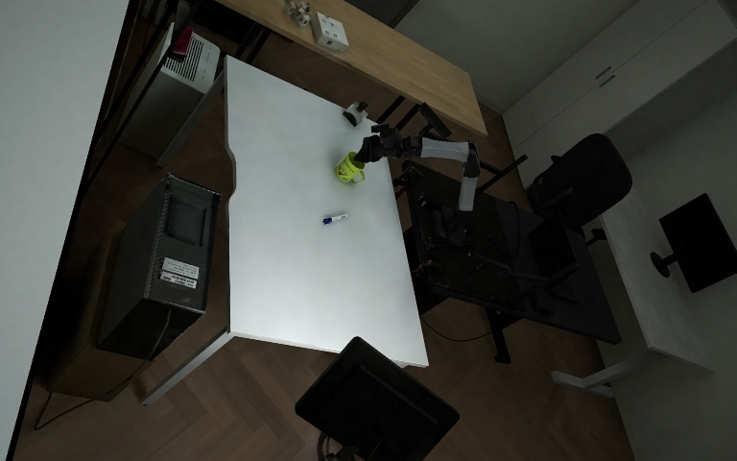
Depth to the green mug at (352, 169), please. I need it in meters.
Answer: ~2.42 m
Looking at this photo, what's the depth of the computer at (162, 236) (meters)?
Answer: ~1.67 m
Which is closer to where the photo was taken from, the point at (582, 238) or the white box at (325, 36)?
Answer: the white box at (325, 36)
How far does the point at (309, 265) sit from the computer at (162, 236) (meters)?
Answer: ~0.57 m
